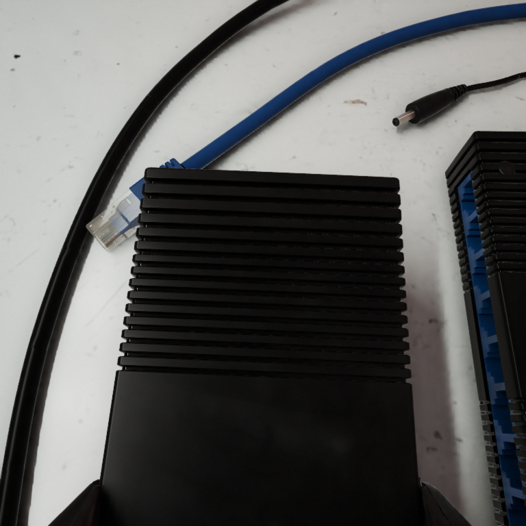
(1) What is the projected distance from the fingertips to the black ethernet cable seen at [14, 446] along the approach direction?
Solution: 3 centimeters
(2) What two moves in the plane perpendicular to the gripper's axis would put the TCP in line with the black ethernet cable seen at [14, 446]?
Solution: Left: 8 centimeters and down: 2 centimeters
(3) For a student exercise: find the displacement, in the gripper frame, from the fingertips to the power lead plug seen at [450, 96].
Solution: Right: 8 centimeters, up: 8 centimeters and forward: 12 centimeters
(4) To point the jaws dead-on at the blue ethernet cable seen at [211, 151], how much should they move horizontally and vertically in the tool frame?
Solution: Left: 2 centimeters and up: 6 centimeters
